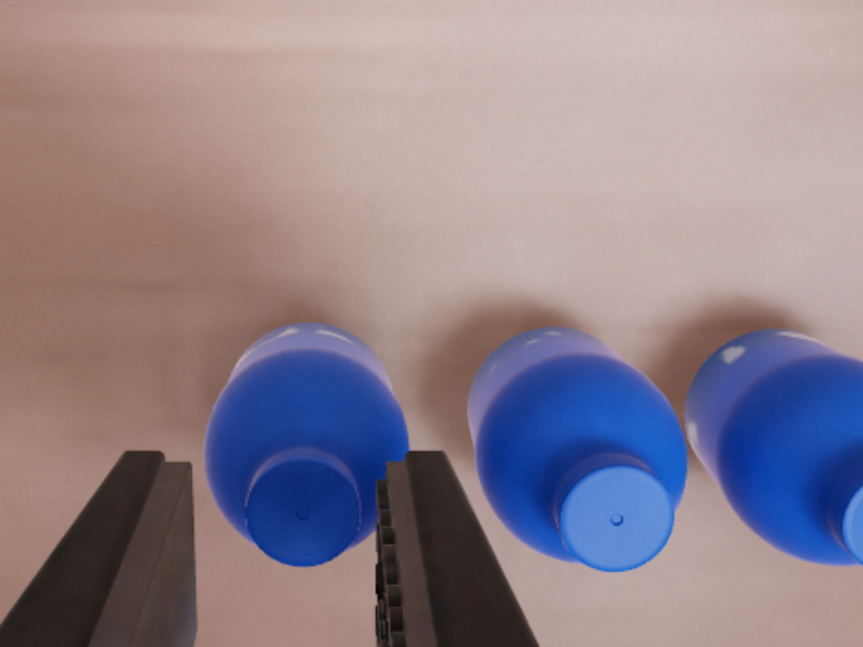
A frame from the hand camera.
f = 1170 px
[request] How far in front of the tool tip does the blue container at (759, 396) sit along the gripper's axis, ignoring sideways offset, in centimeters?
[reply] Something like 2.2 cm.
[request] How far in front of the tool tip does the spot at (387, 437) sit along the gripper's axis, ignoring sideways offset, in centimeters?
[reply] Something like 1.5 cm.
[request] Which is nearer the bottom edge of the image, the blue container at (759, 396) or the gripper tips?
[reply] The gripper tips are nearer the bottom of the image than the blue container at (759, 396).
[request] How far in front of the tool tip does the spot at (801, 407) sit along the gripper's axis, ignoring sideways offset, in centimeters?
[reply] Something like 1.6 cm.
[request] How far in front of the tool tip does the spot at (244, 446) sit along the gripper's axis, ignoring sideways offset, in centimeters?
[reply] Something like 1.2 cm.
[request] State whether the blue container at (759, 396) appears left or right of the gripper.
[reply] Easy: right.
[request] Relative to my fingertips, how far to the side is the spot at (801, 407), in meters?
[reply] Roughly 0.060 m to the right for the spot at (801, 407).
